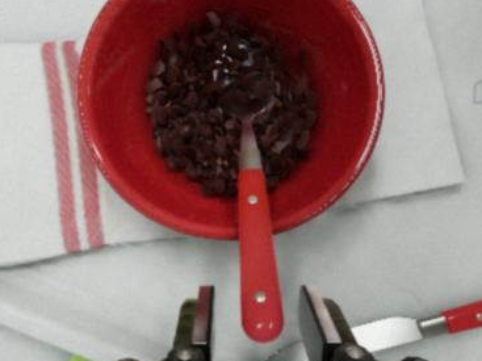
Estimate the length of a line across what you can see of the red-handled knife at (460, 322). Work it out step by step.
Actual span ~ 1.5 cm
Opposite edges: (457, 307), (462, 331)
Span in the image = sqrt((462 - 457)**2 + (331 - 307)**2) = 25 px
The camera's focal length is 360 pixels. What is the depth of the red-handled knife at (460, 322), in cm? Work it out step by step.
Distance from the camera = focal length * actual span / span in the image = 360 * 1.5 / 25 = 21.6 cm
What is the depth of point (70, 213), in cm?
23.2
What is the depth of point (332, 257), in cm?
24.4
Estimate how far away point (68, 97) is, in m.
0.24
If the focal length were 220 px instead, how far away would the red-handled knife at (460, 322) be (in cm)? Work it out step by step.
Distance from the camera = focal length * actual span / span in the image = 220 * 1.5 / 25 = 13.2 cm
